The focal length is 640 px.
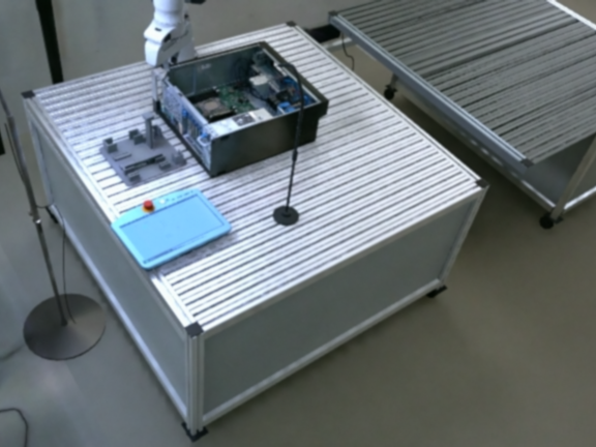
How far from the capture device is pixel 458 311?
271.1cm

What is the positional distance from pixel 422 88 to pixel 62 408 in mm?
1836

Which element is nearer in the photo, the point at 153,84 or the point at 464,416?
the point at 153,84

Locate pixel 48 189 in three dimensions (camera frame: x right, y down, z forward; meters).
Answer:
(-1.014, -0.136, 2.604)

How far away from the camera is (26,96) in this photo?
89.85 inches

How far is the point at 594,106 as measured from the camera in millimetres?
2675

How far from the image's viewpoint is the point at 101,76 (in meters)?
2.422

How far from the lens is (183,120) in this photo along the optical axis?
2.172m

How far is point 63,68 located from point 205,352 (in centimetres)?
185.5

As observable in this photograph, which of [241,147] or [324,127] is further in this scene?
[324,127]

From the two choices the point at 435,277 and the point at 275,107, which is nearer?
the point at 275,107

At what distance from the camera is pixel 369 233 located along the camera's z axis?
6.645 feet

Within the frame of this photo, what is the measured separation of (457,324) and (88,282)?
1529mm

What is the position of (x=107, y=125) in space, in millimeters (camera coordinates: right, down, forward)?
(-666, -341, 2237)

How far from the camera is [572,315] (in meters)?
2.771

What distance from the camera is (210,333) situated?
1735 mm

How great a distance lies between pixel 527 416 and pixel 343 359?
0.726 metres
